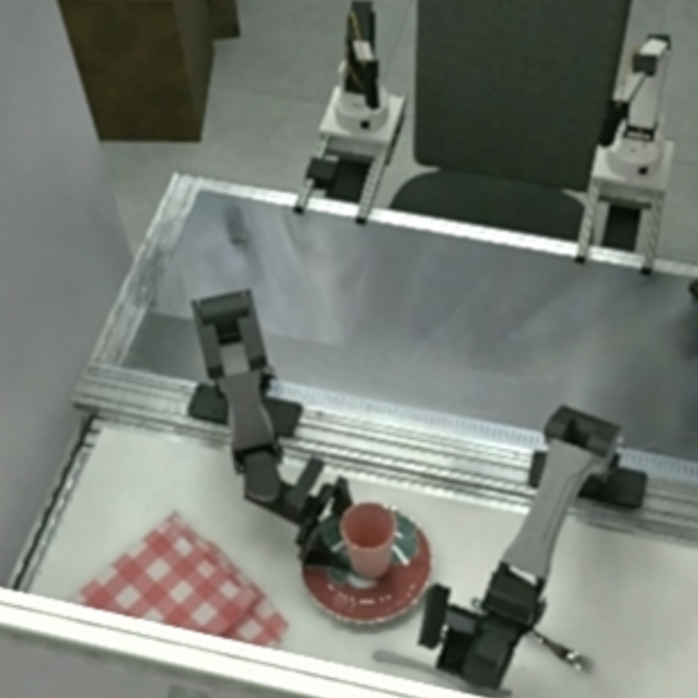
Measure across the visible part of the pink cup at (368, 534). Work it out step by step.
True size: about 13.0 cm
Opposite edges: (368, 500), (368, 577)
Apparent size = 577 - 500 = 77 px
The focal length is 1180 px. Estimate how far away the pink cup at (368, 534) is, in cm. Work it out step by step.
Depth = focal length * true size / apparent size = 1180 * 13.0 / 77 = 199.2 cm
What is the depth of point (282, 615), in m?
1.911
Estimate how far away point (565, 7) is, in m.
2.377
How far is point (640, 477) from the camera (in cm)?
201.7
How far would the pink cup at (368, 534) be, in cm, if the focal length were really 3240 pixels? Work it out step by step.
Depth = focal length * true size / apparent size = 3240 * 13.0 / 77 = 547.0 cm
